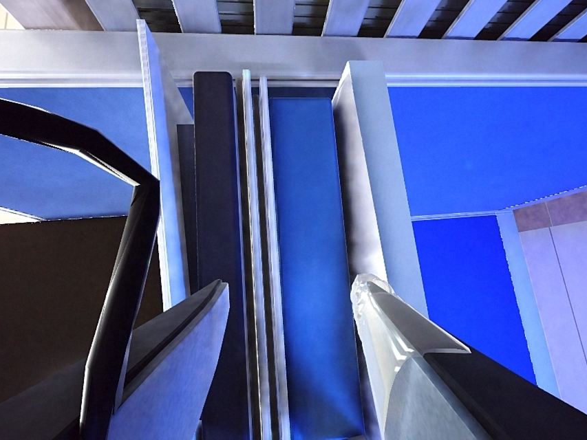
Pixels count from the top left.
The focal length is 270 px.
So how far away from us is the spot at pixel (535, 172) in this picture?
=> 18.5 inches
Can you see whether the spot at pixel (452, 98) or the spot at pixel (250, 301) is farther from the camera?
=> The spot at pixel (452, 98)
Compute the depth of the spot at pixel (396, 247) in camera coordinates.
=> 6.1 inches
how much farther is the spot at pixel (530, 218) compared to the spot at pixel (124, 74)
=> 24.8 inches
